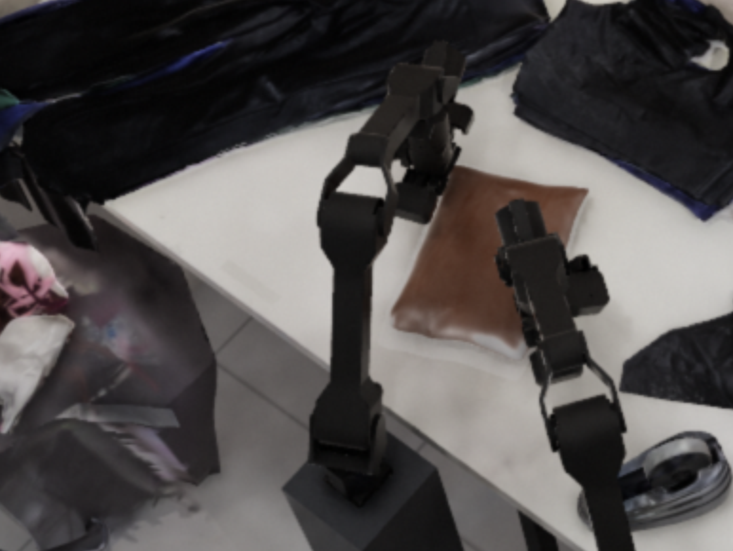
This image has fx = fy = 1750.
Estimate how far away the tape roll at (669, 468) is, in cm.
209.0
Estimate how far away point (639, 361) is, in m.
2.260
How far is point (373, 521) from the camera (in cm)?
216.5
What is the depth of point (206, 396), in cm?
286.6
